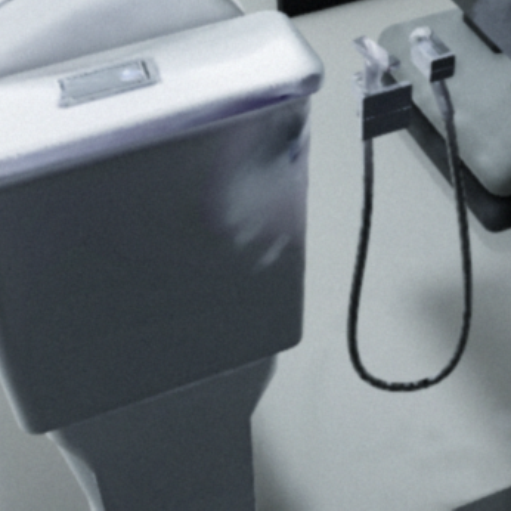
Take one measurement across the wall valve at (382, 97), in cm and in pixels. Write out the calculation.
Real size ≈ 8.9 cm
Edge pixels: (373, 41), (389, 132)
Size in pixels = √((389 − 373)² + (132 − 41)²) = 92 px
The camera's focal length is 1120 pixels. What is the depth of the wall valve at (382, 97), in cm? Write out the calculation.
Distance from the camera = focal length × real size ÷ size in pixels = 1120 × 8.9 ÷ 92 = 108.3 cm
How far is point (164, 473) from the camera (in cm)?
136.5
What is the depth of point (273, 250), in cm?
113.9
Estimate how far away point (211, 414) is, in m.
1.289
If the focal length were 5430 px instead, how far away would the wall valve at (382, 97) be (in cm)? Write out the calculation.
Distance from the camera = focal length × real size ÷ size in pixels = 5430 × 8.9 ÷ 92 = 525.3 cm
